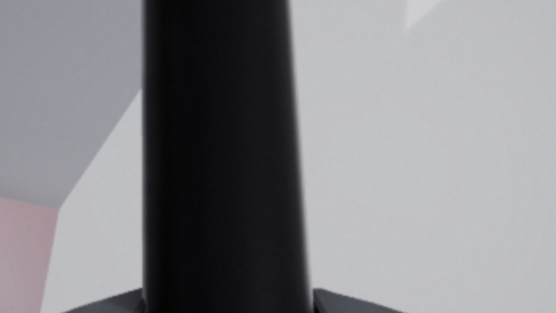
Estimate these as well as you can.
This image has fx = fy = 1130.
Please report the distance between the lens and point (265, 207). Report lengths in millimeters. It's roughly 108 millimetres from the lens.
Compute the depth of point (177, 44) in camera coordinates. Report lengths in millimeters. 117 millimetres, roughly.
please estimate depth for point (166, 110)
Report lengths in millimeters. Depth: 114 millimetres.
Point (143, 53) is less than 70 millimetres from camera, true? Answer yes or no. no
How far from the camera would you say point (201, 155) is? Report lengths in millimeters. The camera is 110 millimetres from point (201, 155).
Kindly provide the distance between point (201, 155) and point (166, 110). Report lengths in millimeters. approx 7 millimetres
What's the range from the camera to point (187, 252)? Report lengths in millimeters. 106 millimetres or so.
So how far away from us is point (293, 165) in this picture? Report lengths in millimeters. Estimated at 114 millimetres.
